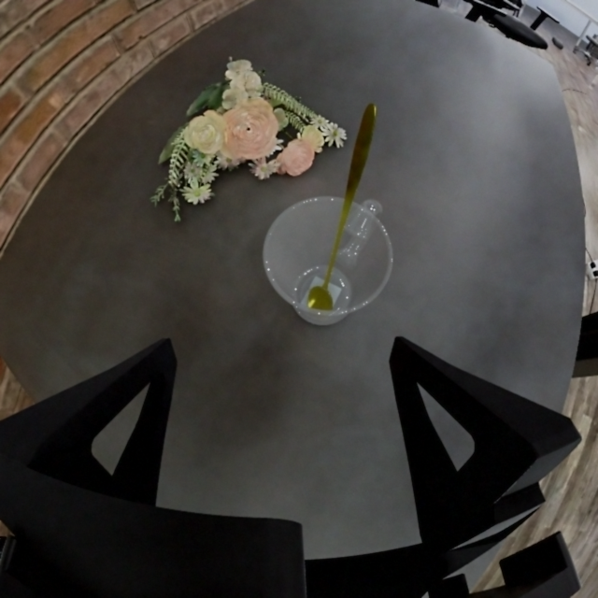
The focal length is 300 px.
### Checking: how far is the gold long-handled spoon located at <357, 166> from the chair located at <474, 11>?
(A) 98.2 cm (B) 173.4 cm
(B)

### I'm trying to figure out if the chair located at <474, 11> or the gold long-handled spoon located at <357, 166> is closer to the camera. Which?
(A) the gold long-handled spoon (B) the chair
(A)

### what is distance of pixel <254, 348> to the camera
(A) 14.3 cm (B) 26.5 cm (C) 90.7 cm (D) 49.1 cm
(B)

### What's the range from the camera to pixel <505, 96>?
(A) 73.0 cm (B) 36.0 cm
(B)

